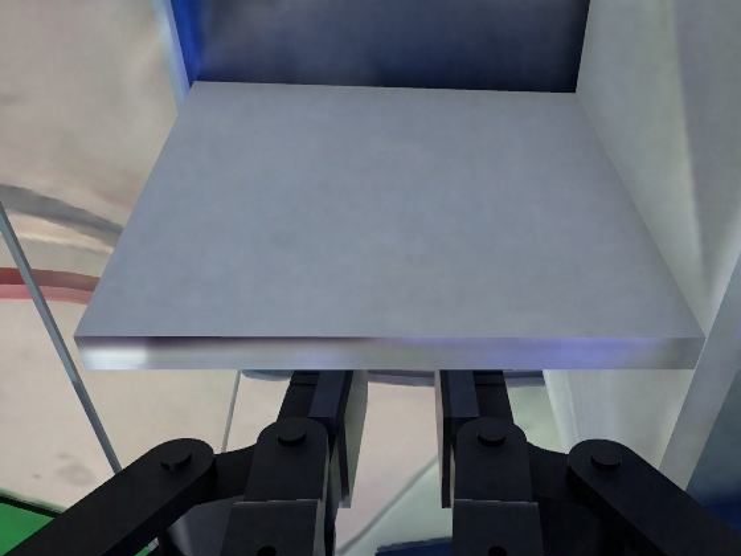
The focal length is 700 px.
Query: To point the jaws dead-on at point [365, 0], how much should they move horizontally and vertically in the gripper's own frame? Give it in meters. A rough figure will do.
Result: It's 0.01 meters left and 0.08 meters up in the gripper's frame.
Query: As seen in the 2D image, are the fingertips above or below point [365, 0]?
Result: The fingertips appear below point [365, 0] in the 2D image.
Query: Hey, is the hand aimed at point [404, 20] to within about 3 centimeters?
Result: No.
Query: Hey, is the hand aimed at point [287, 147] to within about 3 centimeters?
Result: No.
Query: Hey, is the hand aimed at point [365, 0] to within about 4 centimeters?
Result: No.
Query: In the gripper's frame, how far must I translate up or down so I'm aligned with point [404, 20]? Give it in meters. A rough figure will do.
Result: The TCP, moving up or down in the gripper's own frame to center on point [404, 20], needs to go 0.07 meters up.
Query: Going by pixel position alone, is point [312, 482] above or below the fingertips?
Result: Point [312, 482] appears below the fingertips in the photo.
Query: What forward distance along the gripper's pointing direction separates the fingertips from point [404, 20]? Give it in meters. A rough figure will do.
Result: It's 0.03 meters.
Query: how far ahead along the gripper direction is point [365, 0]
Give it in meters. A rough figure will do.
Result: Still 0.03 meters.
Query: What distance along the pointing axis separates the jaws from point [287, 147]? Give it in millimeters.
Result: Point [287, 147]: 6 millimeters.
